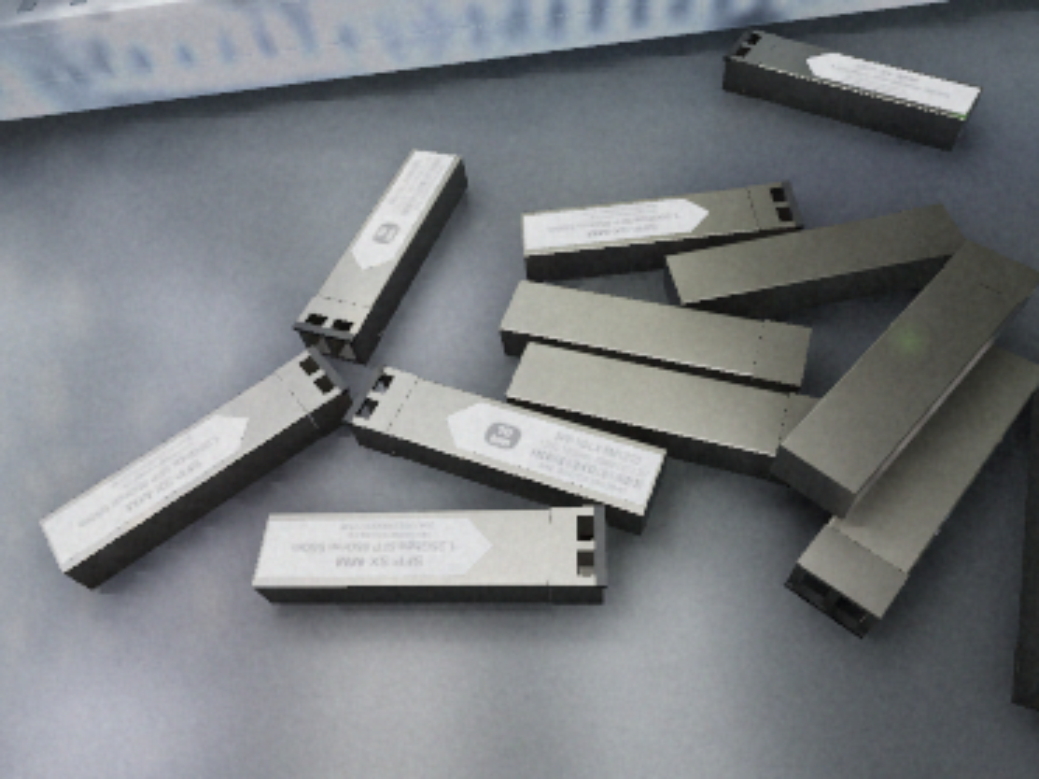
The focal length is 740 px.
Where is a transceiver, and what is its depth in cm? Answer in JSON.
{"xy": [751, 267], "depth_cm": 14.4}
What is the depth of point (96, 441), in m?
0.149
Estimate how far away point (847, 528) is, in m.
0.114
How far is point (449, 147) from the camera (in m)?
0.187
